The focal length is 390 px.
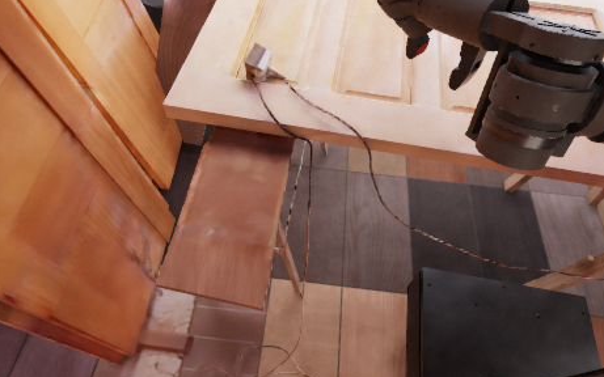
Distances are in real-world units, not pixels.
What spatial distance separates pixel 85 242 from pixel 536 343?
140.1cm

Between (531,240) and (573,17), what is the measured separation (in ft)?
3.295

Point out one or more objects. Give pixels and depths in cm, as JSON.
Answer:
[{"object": "brown wooden board", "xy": [239, 255], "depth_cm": 78.2}, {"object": "small corded box", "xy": [258, 71], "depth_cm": 98.8}]

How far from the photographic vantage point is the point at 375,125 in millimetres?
941

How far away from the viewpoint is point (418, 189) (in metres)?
1.979

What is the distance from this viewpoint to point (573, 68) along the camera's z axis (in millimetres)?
431

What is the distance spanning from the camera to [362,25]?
1.177 meters

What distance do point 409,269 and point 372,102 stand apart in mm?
991

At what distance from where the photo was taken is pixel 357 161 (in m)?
2.055

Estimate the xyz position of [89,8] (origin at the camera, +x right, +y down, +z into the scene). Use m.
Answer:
(-0.770, -0.653, 1.407)

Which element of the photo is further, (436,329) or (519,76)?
(436,329)

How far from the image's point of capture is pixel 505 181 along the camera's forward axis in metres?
2.022

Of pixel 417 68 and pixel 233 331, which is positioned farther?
pixel 233 331

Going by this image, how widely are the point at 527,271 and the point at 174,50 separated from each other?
1840mm

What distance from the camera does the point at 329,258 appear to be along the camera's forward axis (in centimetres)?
174.6

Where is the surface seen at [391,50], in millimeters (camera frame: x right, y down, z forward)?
(250, -388, 1119)

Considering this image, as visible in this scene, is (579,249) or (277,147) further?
(579,249)

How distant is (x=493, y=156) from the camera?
486mm
